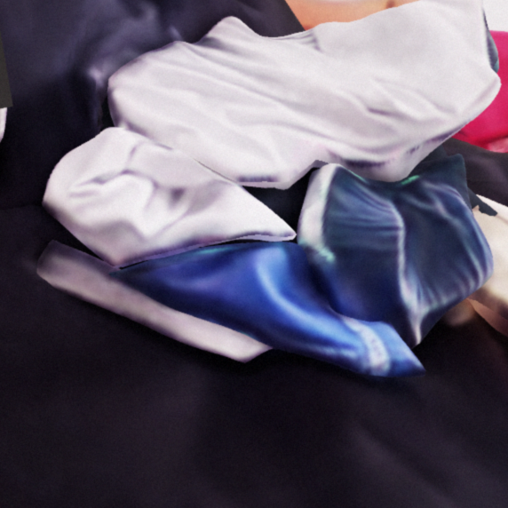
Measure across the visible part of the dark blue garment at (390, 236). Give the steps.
Real size ≈ 7.2 cm
Edge pixels: (374, 180), (422, 340)
Size in pixels = √((422 - 374)² + (340 - 180)²) = 167 px
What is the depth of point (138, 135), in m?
0.341
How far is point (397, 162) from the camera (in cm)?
39.7
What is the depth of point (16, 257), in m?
0.330
